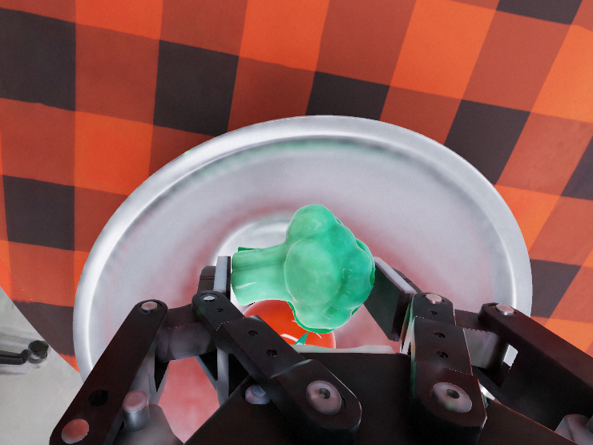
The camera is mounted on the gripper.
* **the green broccoli toy at (320,294) distance from lens (cm):** 13
* **foreground pick, point (28,404) vs point (310,297):** point (310,297)
* **3D distance between the green broccoli toy at (320,294) and point (465,244) (cm):** 7
* **point (251,85) depth (cm):** 19
* **point (465,244) z-depth (cm):** 17
* **Euclidean point (369,185)–point (251,85) (cm):** 8
* **line length point (28,404) to point (82,154) (cm):** 135
